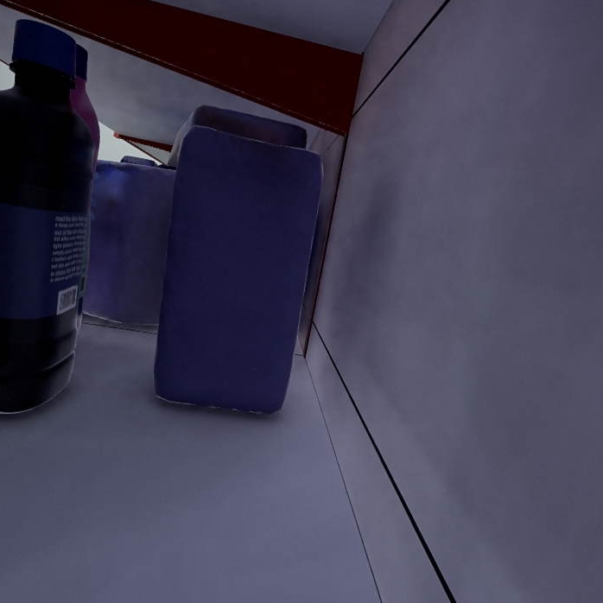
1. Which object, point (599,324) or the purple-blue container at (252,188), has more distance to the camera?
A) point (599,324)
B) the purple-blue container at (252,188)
B
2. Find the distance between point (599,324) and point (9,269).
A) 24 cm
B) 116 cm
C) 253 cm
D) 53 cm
A
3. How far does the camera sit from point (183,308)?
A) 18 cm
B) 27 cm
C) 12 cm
B
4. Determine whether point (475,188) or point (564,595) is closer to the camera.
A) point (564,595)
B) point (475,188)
A
